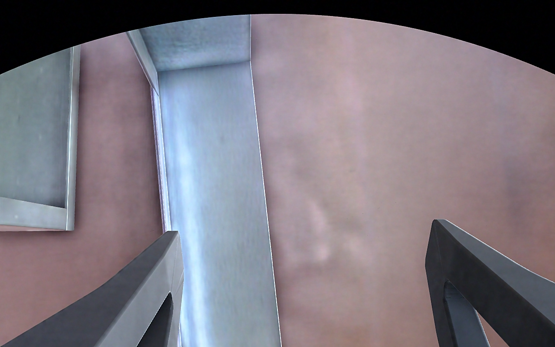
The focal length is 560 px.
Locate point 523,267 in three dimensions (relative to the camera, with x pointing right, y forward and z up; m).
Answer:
(0.043, 0.098, -0.016)

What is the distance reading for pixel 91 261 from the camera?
20.0 centimetres

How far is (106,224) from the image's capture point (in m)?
0.202

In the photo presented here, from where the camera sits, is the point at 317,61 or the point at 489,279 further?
the point at 317,61

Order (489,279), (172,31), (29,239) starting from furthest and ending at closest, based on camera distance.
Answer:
(29,239) > (172,31) > (489,279)

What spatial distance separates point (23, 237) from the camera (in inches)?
7.91

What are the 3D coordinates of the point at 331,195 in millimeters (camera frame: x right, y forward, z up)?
(20, 203, -8)

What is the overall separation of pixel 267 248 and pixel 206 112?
54 millimetres

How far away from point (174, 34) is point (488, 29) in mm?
172

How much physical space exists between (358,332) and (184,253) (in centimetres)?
6.7

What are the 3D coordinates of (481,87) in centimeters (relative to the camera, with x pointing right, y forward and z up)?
(7.6, 20.8, 3.2)

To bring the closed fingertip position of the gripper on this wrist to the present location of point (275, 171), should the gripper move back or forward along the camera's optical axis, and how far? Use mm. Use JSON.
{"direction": "forward", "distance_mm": 70}

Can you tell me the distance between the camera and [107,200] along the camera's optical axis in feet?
0.665

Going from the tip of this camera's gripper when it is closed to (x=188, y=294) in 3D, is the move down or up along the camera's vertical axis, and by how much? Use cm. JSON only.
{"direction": "down", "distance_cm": 2.5}

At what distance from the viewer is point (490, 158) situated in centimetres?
20.5

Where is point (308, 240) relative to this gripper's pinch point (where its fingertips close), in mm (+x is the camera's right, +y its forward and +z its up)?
(5, 67, -7)

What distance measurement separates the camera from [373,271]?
0.200 m

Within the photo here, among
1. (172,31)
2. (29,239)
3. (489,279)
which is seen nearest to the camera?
(489,279)

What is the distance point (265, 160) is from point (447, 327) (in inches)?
4.02

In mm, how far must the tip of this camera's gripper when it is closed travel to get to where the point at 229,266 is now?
70

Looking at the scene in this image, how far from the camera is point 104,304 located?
9.0cm

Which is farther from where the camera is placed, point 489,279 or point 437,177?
point 437,177

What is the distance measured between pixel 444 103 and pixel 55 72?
0.470 ft

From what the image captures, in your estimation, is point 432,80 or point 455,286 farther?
point 432,80

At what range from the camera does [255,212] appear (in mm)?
201

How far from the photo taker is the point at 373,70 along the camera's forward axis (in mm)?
209

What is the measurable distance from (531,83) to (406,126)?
0.050 metres
